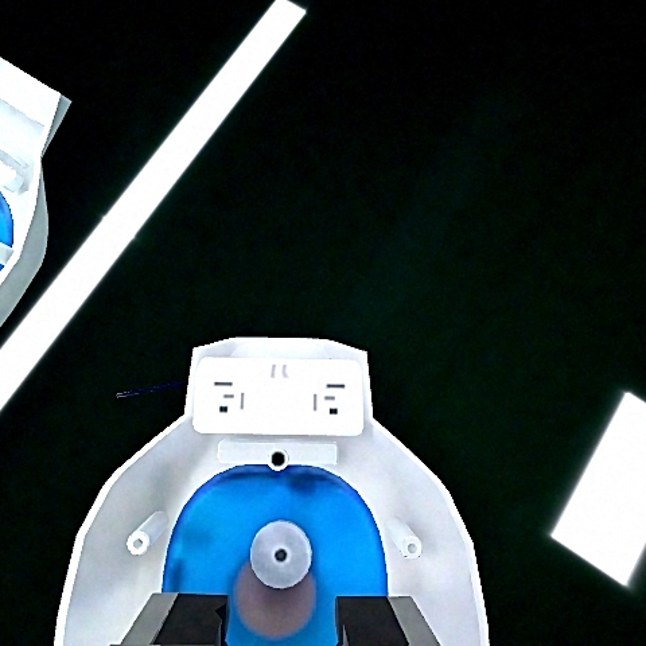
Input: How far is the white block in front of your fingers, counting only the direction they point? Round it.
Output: About 1 cm
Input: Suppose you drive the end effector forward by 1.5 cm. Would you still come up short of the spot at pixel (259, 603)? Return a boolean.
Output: True
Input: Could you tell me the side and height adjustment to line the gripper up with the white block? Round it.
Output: Right by 0 cm and up by 5 cm
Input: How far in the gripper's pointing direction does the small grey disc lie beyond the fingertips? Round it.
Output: About 2 cm
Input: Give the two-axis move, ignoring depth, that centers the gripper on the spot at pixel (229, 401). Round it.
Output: Left by 1 cm and up by 4 cm
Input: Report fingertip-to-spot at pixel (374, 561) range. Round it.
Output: About 3 cm
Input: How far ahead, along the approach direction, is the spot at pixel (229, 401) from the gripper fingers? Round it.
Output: About 1 cm
